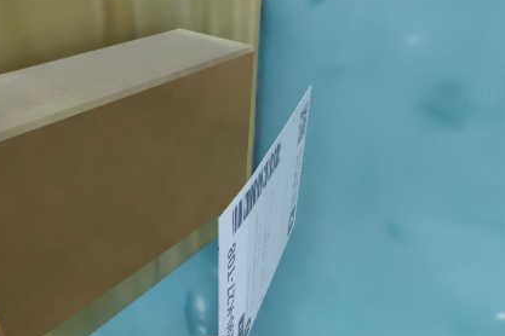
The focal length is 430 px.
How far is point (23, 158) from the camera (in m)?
0.13
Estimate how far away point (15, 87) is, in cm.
15.5
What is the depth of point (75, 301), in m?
0.18
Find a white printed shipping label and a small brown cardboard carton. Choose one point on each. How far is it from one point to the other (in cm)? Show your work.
White printed shipping label: pixel (259, 244), depth ≈ 15.5 cm
Small brown cardboard carton: pixel (46, 181), depth ≈ 14.3 cm
Gap in the image plane ≈ 7.5 cm
Depth gap = 15.5 - 14.3 = 1.2 cm
Distance = √(gap in the image plane² + depth gap²) = √(7.5² + 1.2²) = 7.6 cm
